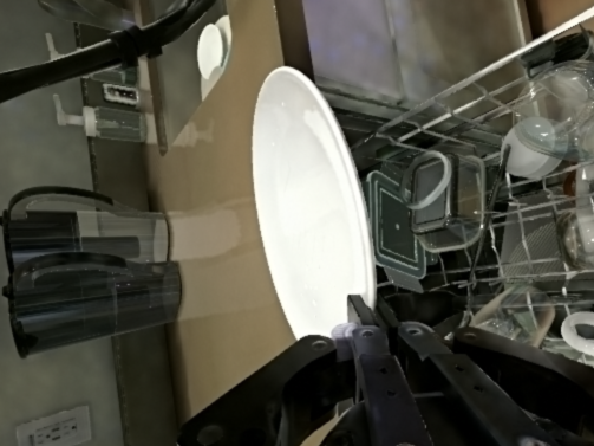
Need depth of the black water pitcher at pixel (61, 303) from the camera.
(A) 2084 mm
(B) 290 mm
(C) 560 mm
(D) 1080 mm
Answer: C
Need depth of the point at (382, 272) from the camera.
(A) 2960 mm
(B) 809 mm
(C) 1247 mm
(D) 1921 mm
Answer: C
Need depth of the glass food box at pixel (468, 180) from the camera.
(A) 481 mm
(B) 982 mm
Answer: A
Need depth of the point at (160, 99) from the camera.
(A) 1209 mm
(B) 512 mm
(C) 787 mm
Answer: C
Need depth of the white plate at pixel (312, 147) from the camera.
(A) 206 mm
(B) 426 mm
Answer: A
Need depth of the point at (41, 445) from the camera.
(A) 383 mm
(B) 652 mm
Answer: B
